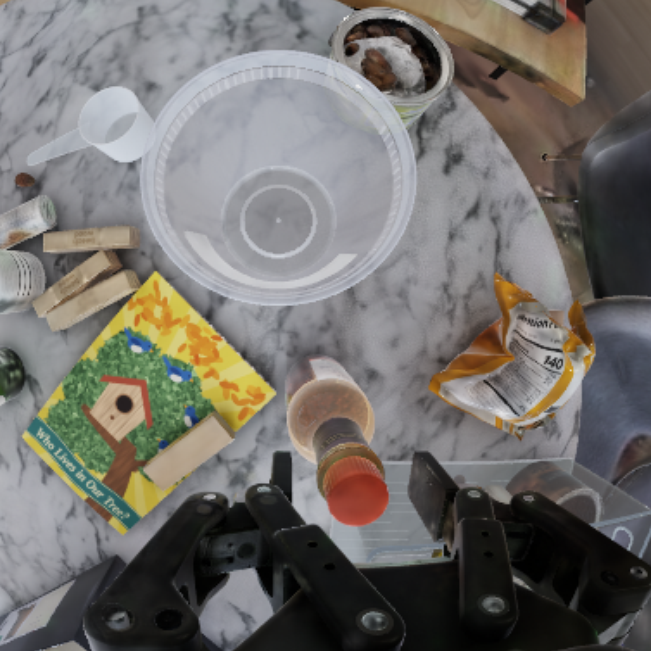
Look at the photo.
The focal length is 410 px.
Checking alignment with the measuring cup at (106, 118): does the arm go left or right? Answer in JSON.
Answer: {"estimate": "left"}
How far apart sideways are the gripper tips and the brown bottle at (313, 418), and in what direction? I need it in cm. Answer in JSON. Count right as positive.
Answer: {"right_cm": -1.2}
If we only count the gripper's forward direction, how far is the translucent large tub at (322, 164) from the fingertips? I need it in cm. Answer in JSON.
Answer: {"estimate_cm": 12.0}
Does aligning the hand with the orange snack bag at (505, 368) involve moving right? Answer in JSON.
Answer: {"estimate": true}
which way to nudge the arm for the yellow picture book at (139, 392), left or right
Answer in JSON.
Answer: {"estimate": "left"}
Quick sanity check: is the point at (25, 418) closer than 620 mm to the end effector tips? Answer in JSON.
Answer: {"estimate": true}
